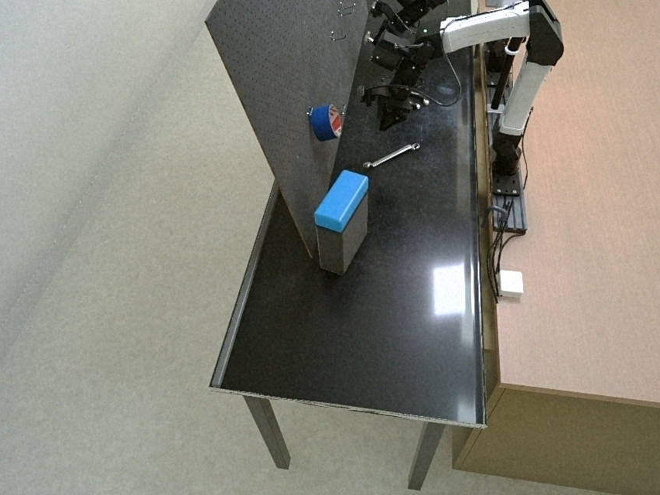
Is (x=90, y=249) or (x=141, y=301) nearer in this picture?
(x=141, y=301)

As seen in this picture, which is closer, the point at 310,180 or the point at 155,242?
the point at 310,180

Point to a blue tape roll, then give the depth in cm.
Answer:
(320, 116), 121.6 cm

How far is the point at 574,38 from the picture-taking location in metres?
1.817

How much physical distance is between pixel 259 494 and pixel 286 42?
4.399ft

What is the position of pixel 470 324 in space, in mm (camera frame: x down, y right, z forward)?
(168, 308, 1095)

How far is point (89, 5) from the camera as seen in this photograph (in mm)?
2256

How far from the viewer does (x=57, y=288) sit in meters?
2.135

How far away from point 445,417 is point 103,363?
1.440 meters

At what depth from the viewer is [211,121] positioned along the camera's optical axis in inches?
110.38

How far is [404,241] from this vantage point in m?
1.246

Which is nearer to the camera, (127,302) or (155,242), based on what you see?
(127,302)

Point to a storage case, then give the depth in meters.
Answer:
(345, 220), 1.059 meters

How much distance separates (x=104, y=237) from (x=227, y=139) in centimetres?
83.0

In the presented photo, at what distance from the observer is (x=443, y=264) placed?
47.10 inches

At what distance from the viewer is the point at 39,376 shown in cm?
188.2

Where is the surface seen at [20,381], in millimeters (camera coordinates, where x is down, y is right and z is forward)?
(507, -1169, 1872)

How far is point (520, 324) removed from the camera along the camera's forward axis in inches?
43.73

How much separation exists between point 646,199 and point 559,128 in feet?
1.090
